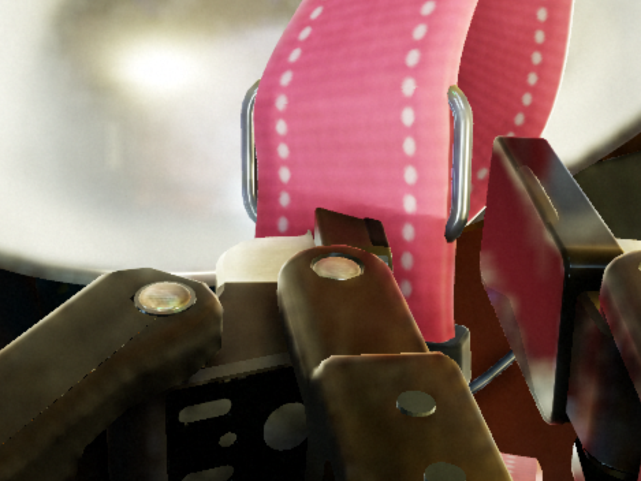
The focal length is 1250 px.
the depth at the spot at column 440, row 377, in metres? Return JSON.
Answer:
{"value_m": 0.102}
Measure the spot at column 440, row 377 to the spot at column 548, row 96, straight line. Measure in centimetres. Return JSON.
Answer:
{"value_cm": 8.5}
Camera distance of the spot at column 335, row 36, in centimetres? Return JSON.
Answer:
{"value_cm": 14.3}
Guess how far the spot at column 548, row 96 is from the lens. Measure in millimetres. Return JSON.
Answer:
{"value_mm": 177}
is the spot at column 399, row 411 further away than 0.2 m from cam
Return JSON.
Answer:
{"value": false}
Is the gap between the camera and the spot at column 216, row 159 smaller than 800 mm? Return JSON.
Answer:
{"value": true}
